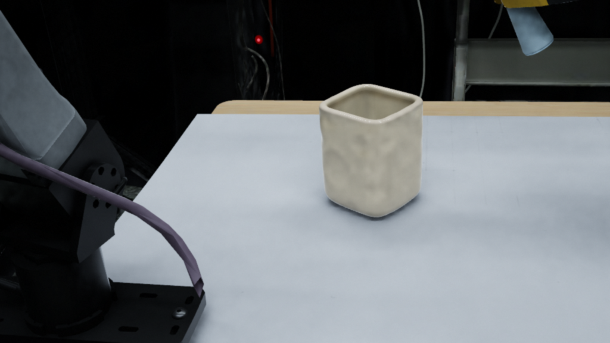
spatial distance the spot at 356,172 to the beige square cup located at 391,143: 4 centimeters
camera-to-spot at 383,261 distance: 59 centimeters
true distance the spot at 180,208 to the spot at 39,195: 25 centimeters
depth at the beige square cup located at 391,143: 62 centimeters
